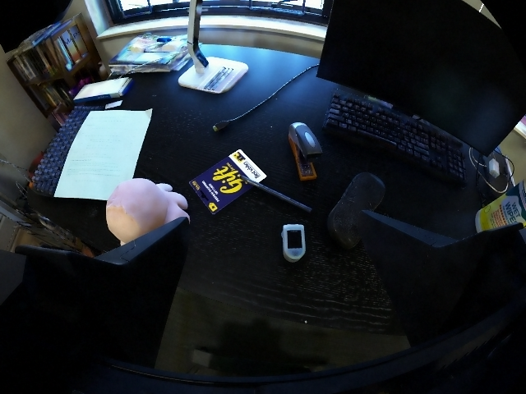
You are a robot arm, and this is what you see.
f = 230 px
[request] If the end effector wanted to touch the black glasses case at (340, 228), how should it shift along each of its own axes? Use a full sentence.
[reply] From the current fingertip position, the black glasses case at (340, 228) is reached by moving 134 millimeters right, 133 millimeters down and 220 millimeters forward.
[request] Along the gripper's pointing direction, how far is the fingertip plane from the gift card at (217, 190)? Use a full sentence.
[reply] The gripper's remaining advance to be level with the gift card at (217, 190) is 324 millimeters.
[request] my fingertips and point (339, 268): how far apart? Use a full sentence.
[reply] Point (339, 268) is located 323 millimeters from the end effector's fingertips.
